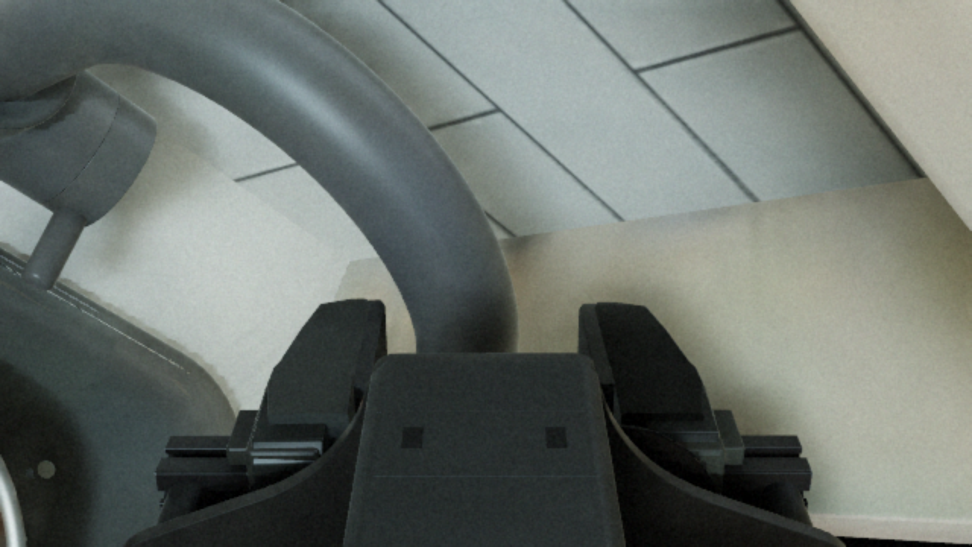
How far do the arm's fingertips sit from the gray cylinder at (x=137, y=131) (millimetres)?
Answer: 105
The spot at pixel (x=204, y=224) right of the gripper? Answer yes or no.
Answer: No.
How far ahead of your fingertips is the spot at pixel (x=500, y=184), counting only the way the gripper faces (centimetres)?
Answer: 7.4
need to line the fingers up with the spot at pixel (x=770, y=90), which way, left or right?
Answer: right
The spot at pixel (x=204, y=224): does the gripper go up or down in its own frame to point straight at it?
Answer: down
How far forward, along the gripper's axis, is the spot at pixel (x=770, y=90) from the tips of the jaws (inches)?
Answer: 0.9
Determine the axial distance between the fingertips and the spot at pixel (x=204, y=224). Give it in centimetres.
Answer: 10.7
